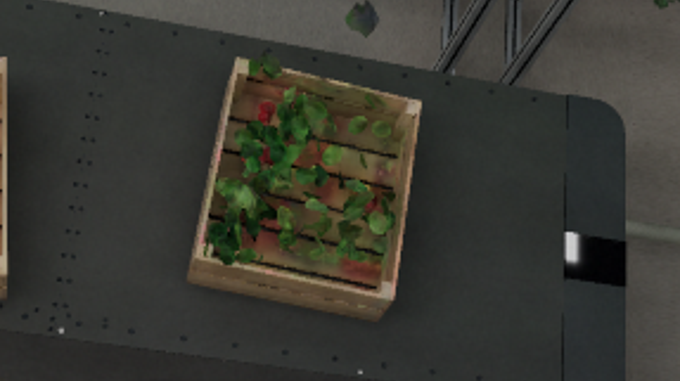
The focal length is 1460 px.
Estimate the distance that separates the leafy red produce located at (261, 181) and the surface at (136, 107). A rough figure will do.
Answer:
36 cm
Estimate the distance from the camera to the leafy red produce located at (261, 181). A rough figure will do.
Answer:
278 cm
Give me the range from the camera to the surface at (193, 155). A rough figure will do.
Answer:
296 cm
